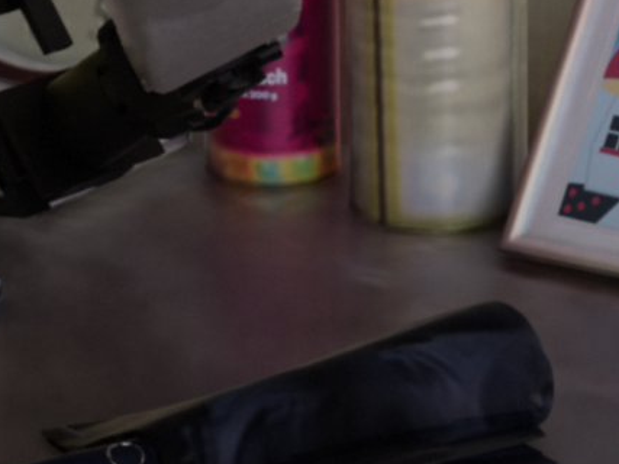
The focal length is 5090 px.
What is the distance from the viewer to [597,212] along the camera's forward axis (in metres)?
2.869

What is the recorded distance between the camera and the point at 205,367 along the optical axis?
107.04 inches

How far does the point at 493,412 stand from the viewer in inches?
100.85

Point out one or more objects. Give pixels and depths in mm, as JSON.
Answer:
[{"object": "cylinder tin", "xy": [470, 135], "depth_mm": 2928}, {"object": "black folding umbrella", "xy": [254, 448], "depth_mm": 2493}]

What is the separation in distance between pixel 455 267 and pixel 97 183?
8.41 inches

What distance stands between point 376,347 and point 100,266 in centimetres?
36.8

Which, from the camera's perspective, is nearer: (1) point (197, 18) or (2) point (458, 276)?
(1) point (197, 18)

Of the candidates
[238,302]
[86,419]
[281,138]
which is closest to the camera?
[86,419]

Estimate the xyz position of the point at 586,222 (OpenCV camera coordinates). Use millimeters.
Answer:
(156, -5, 2870)

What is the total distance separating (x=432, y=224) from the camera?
2.941 metres

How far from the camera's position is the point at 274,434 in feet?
8.198

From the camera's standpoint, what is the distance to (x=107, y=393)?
105.55 inches

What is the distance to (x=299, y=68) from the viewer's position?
3004mm

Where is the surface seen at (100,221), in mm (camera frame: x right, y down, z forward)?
(-122, -6, 2967)

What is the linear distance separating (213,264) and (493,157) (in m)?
0.180

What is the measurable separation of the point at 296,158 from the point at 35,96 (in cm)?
20.8

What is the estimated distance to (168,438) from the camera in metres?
2.478

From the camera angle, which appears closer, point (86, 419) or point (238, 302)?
point (86, 419)
